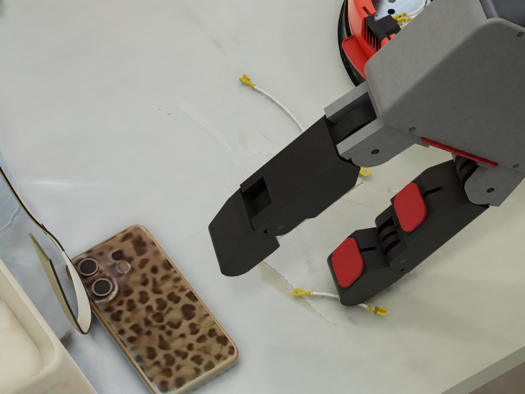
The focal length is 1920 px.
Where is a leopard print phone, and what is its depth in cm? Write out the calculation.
Pixel: (129, 267)
Edges: (113, 340), (190, 284)
Size in the image = √((190 − 113)² + (340 − 284)²) = 95 px
Actual size ≈ 7.5 cm
Distance = focal length × actual size ÷ size in the image = 1920 × 7.5 ÷ 95 = 151.6 cm
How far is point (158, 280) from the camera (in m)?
1.50
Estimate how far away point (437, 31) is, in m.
1.26
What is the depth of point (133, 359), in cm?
145.8
